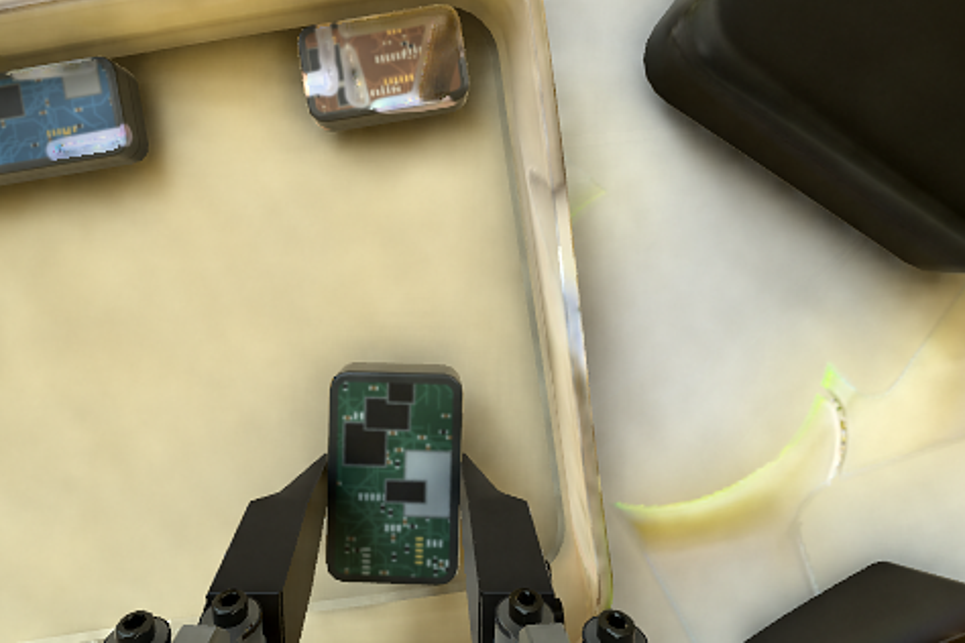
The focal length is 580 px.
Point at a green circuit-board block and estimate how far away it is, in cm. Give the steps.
Pixel: (400, 418)
Endpoints: (391, 583), (396, 364)
Span in pixels = √((396 − 391)² + (583 − 364)²) = 219 px
Physical span ≈ 5.5 cm
Depth = focal length × physical span ÷ span in pixels = 580 × 5.5 ÷ 219 = 14.6 cm
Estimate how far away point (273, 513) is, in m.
0.12
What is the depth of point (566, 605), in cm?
16.3
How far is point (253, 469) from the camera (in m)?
0.18
